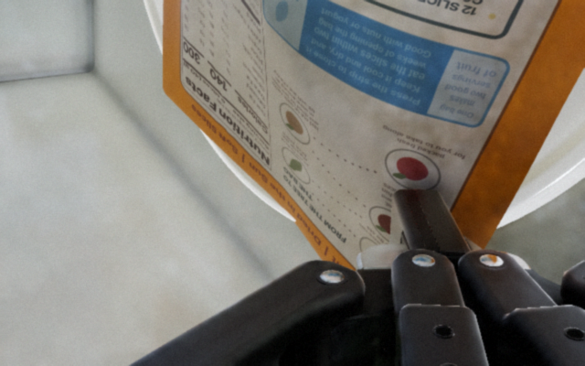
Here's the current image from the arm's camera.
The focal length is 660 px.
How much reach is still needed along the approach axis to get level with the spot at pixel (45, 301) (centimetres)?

5.0 centimetres.

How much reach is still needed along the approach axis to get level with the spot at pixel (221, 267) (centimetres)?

8.0 centimetres.

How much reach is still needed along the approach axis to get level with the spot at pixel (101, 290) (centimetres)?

5.9 centimetres.

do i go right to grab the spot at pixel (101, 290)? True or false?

False.

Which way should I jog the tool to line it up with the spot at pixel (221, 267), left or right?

Left, no doubt.

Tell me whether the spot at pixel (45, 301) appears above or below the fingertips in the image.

In the image, the spot at pixel (45, 301) is below the fingertips.

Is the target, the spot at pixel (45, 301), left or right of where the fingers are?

Left, no doubt.

